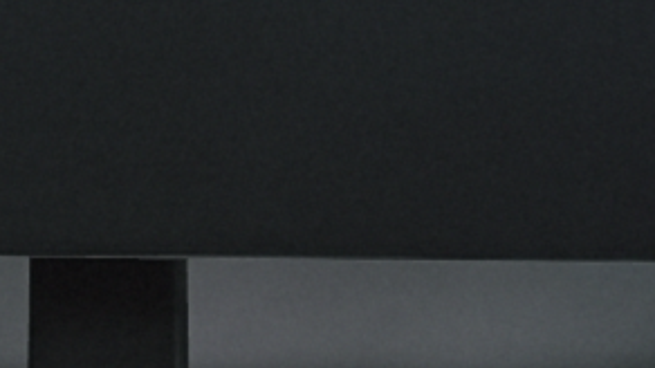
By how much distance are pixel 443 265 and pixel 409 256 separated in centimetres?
9.5

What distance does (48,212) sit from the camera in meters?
0.085

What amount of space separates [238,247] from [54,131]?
0.014 m

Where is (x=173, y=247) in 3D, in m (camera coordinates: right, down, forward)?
(-0.010, 0.004, 0.086)

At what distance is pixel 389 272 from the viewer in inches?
7.28

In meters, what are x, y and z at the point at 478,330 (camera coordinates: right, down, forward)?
(0.023, 0.022, 0.213)

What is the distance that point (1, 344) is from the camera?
8.16 inches

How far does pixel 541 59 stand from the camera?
96 mm

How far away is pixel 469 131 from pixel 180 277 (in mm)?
22

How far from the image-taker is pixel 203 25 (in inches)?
3.64

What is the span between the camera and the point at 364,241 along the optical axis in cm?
8.9

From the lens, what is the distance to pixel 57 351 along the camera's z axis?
0.088m

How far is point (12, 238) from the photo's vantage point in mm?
84

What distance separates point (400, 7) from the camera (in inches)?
3.77

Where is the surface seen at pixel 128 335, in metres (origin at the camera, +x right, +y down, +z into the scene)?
(-0.013, 0.010, 0.089)
